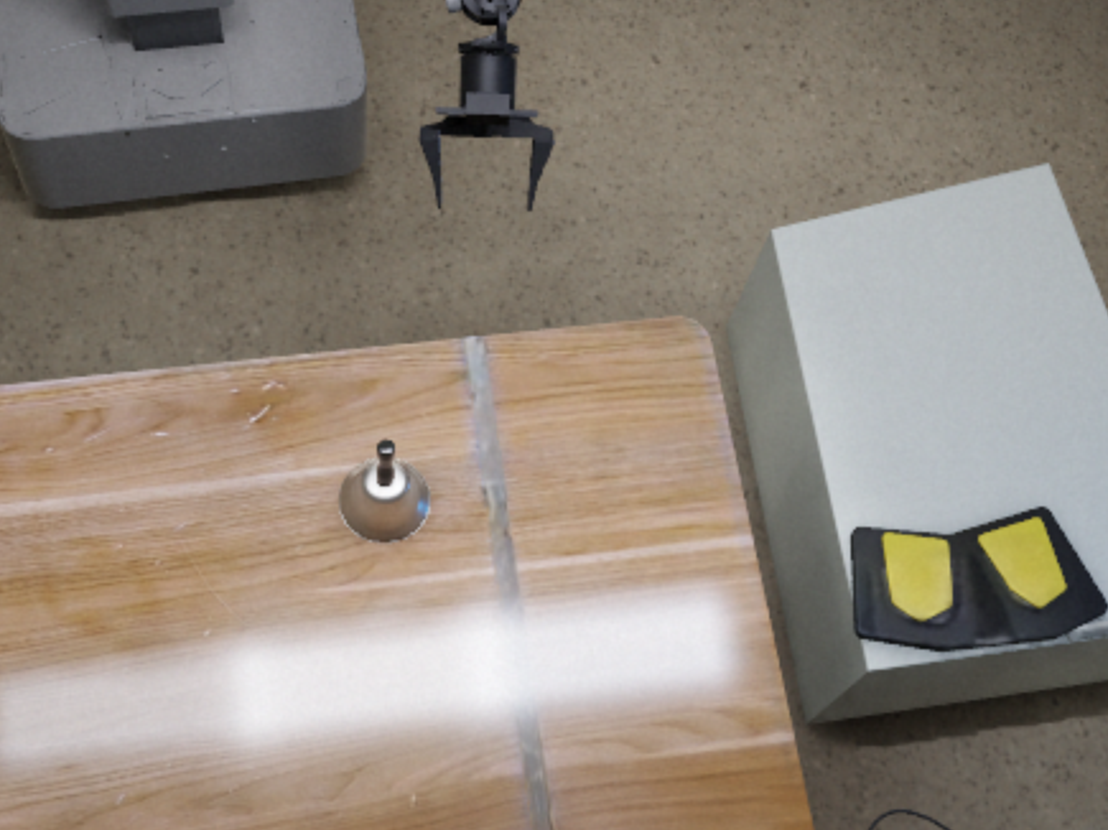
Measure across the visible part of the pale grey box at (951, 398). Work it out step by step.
Physical size ≈ 68.8 cm
Opposite edges: (903, 198), (1021, 691)
Apparent size = sqrt((1021 - 903)^2 + (691 - 198)^2) = 507 px
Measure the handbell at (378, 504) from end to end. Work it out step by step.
Physical size ≈ 7.7 cm
Opposite edges: (352, 531), (416, 468)
Apparent size = sqrt((416 - 352)^2 + (531 - 468)^2) = 90 px
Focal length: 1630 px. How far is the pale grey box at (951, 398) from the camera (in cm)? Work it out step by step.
Distance from the camera = focal length * physical size / apparent size = 1630 * 68.8 / 507 = 221.2 cm
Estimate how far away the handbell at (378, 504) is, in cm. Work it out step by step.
Distance from the camera = focal length * physical size / apparent size = 1630 * 7.7 / 90 = 139.5 cm
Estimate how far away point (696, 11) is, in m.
2.711
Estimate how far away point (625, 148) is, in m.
2.587
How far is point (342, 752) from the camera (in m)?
1.301
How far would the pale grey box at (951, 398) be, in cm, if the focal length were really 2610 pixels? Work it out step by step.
Distance from the camera = focal length * physical size / apparent size = 2610 * 68.8 / 507 = 354.2 cm
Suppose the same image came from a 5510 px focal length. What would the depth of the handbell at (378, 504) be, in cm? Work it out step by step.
Distance from the camera = focal length * physical size / apparent size = 5510 * 7.7 / 90 = 471.4 cm
